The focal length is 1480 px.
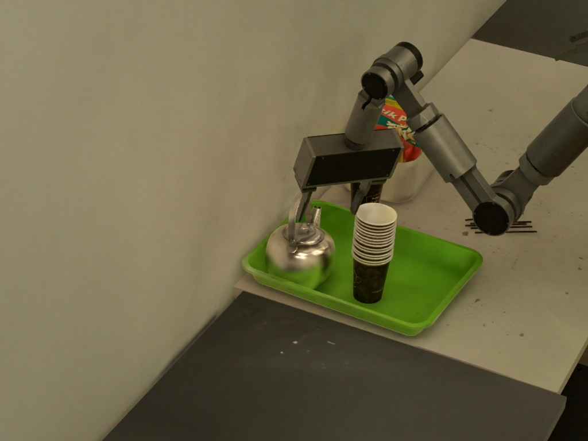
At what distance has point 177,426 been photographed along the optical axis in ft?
7.59

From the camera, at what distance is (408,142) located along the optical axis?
9.621 ft

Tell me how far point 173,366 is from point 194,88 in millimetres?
473

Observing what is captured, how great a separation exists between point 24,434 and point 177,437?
28.4 centimetres

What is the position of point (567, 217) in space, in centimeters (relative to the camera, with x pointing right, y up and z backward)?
(53.5, 0.6, -290.2)

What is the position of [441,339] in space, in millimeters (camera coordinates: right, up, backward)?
(254, -204, -2542)

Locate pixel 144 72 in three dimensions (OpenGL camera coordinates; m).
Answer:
(-0.214, 0.212, -2.122)

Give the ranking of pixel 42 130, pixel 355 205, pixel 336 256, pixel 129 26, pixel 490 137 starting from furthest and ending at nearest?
pixel 490 137
pixel 336 256
pixel 355 205
pixel 129 26
pixel 42 130

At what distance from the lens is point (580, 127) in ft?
7.13

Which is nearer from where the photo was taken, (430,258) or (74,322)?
(74,322)

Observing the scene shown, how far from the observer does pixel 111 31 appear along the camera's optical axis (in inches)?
78.89

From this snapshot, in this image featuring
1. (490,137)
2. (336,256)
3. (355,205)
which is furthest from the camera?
(490,137)

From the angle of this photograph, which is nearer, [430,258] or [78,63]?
[78,63]

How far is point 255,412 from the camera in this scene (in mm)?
2353

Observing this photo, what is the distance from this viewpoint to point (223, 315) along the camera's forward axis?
2.57 metres

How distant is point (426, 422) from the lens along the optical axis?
235.2 cm

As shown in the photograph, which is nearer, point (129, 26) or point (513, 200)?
point (129, 26)

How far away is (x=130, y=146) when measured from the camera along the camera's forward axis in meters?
2.15

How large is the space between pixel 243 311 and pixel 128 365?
11.84 inches

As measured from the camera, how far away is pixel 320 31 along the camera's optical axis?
2693mm

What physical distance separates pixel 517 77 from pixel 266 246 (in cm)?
98.8

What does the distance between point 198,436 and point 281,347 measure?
270 mm

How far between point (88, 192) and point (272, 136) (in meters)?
0.62
